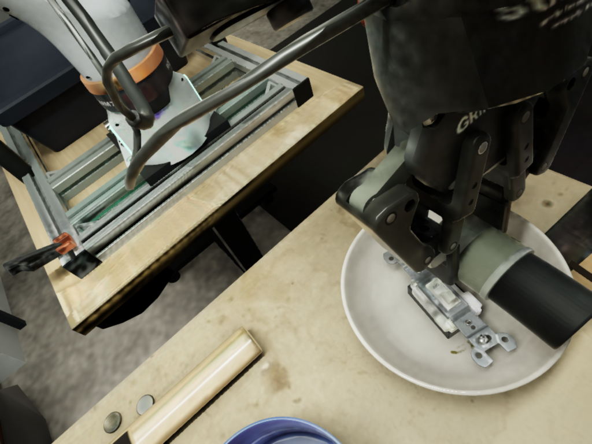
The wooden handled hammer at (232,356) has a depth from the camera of 27.9 centimeters.
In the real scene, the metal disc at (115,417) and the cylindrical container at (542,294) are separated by 32.0 centimeters, point to point.
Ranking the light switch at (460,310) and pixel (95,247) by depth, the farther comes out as pixel (95,247).
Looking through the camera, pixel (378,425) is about 24.5 centimeters away.
